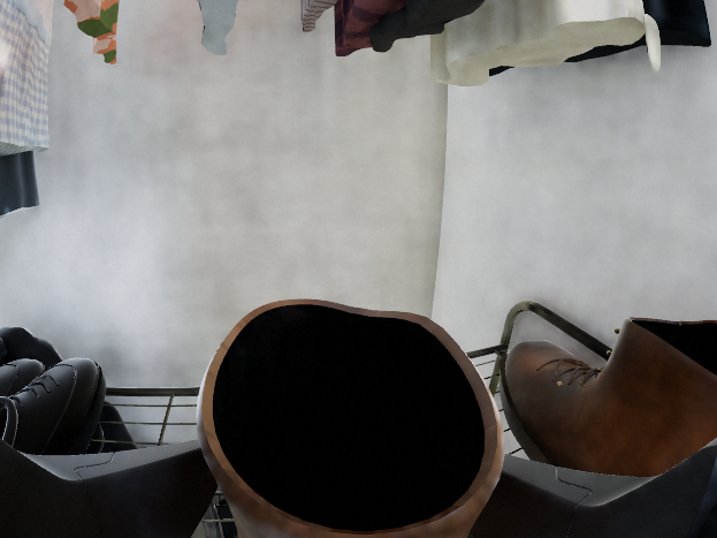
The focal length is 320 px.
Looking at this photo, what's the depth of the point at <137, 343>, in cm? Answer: 53.4 centimetres
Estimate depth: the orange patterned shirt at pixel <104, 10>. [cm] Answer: 19.4 centimetres
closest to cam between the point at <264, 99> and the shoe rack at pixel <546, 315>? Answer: The shoe rack at pixel <546, 315>
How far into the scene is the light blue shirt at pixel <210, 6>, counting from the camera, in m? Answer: 0.224 metres
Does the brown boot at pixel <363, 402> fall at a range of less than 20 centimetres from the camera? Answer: Yep
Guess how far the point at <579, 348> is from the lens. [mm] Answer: 316 millimetres
